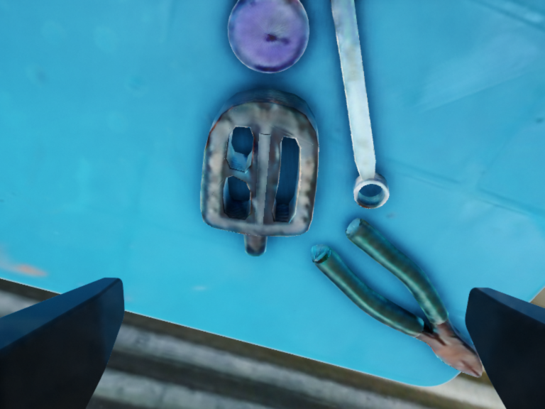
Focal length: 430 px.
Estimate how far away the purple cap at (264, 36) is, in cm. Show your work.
True span ~ 3.8 cm
Opposite edges: (228, 36), (308, 36)
Span in pixels = 308 - 228 = 80 px
Depth = focal length * true span / span in pixels = 430 * 3.8 / 80 = 20.4 cm
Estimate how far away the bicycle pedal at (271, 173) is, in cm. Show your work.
True span ~ 6.2 cm
Opposite edges: (202, 167), (317, 177)
Span in pixels = sqrt((317 - 202)**2 + (177 - 167)**2) = 115 px
Depth = focal length * true span / span in pixels = 430 * 6.2 / 115 = 23.2 cm
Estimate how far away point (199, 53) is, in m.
0.221
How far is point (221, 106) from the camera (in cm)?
23.6
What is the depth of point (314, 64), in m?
0.221
